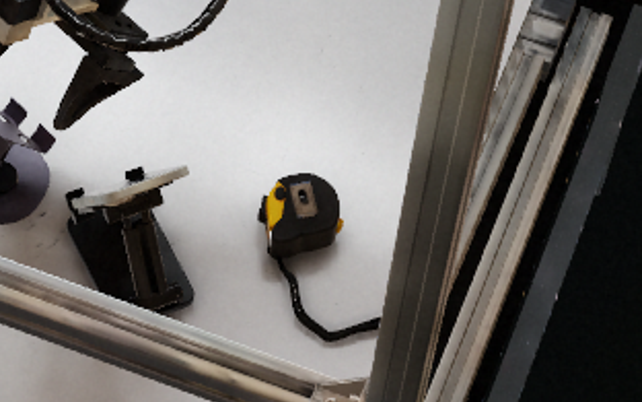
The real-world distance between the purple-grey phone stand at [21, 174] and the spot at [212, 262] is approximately 0.2 meters.
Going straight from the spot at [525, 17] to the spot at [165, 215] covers 0.4 meters.
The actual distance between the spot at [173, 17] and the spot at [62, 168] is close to 0.2 meters.
